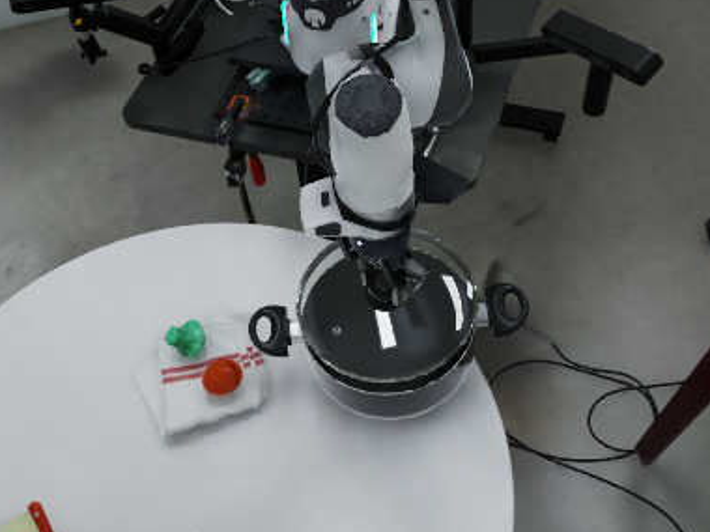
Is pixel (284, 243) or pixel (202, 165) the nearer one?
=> pixel (284, 243)
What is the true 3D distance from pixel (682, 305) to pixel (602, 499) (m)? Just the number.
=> 0.55
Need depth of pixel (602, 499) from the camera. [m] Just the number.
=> 1.90
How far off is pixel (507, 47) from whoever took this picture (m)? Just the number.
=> 1.36
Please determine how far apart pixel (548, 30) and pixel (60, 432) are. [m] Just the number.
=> 0.88
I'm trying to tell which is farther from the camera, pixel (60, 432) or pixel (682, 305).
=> pixel (682, 305)
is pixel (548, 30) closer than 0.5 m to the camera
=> no
